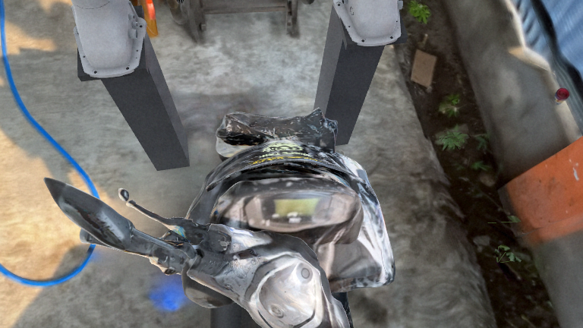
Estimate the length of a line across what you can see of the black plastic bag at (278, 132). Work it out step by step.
Physical size ≈ 27.4 cm
Edge pixels: (217, 137), (337, 129)
Size in pixels = √((337 - 217)² + (137 - 129)²) = 120 px
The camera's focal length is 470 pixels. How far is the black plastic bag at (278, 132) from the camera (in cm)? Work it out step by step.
Distance = focal length · physical size / size in pixels = 470 · 27.4 / 120 = 107.3 cm
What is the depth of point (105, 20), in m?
1.132
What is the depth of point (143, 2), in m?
2.124
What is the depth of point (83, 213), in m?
0.651
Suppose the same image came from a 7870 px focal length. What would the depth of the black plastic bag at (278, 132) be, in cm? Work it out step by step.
Distance = focal length · physical size / size in pixels = 7870 · 27.4 / 120 = 1797.0 cm
